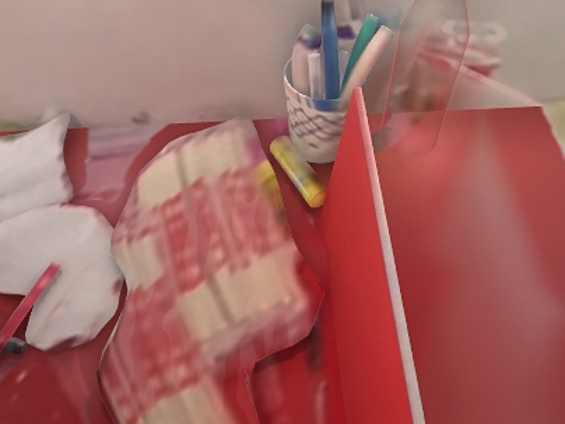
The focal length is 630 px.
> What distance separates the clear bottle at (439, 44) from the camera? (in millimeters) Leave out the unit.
530
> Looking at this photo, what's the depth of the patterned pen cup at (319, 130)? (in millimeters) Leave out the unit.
588
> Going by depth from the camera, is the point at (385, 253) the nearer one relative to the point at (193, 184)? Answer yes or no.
yes
